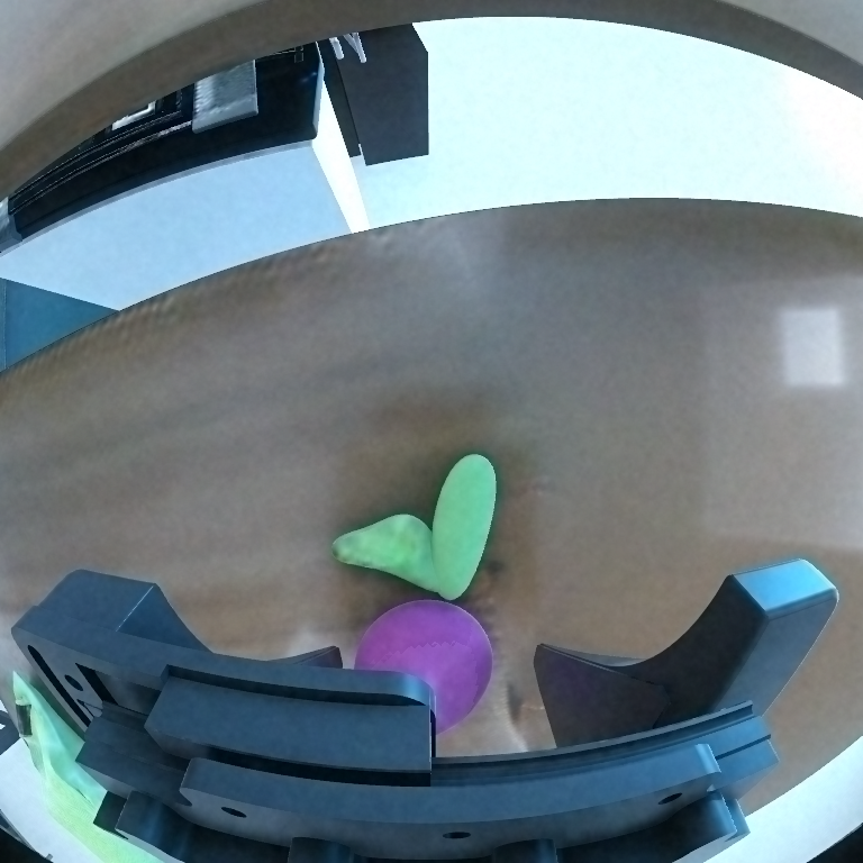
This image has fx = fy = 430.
pointing at the purple toy vegetable at pixel x=464, y=532: required horizontal and vertical move
Reply in plain English.
Answer:
The horizontal and vertical correction to target the purple toy vegetable at pixel x=464, y=532 is 0.9 cm to the right and 5.1 cm up.
sideways move needed to align with the surface at x=618, y=398? Reply in plain English.
Answer:
The side offset from the fingertips to the surface at x=618, y=398 works out to 7.0 cm to the right.
How far should I advance the hand so its fingertips are level with the purple toy vegetable at pixel x=464, y=532? Reply in plain English.
Answer:
The gripper's remaining advance to be level with the purple toy vegetable at pixel x=464, y=532 is 1.1 cm.
Fingertips: closer than 11 cm to the surface at x=821, y=535?
Answer:
no
For the fingertips to meet the surface at x=81, y=360, what sideways, vertical and forward/back shift is required? Reply in plain English.
Answer:
Your fingertips get to the surface at x=81, y=360 if you move the hand 16.8 cm to the left, 10.9 cm up and 4.9 cm forward.
Work out how far the surface at x=618, y=398 is from the camera's viewpoint. Reply in plain English.
Answer:
The distance from the camera to the surface at x=618, y=398 is 15.5 cm.
